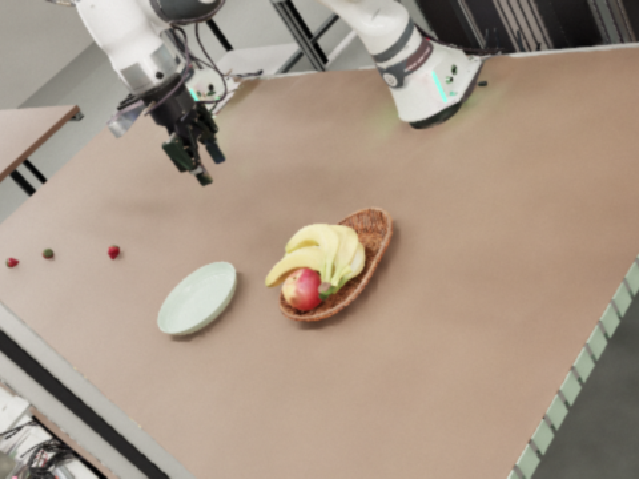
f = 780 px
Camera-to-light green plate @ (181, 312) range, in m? 1.69
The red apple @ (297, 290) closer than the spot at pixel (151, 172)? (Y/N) Y
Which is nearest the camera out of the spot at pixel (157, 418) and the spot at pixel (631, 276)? spot at pixel (631, 276)
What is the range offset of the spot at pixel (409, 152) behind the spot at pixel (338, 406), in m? 0.45
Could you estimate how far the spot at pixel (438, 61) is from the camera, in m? 1.66
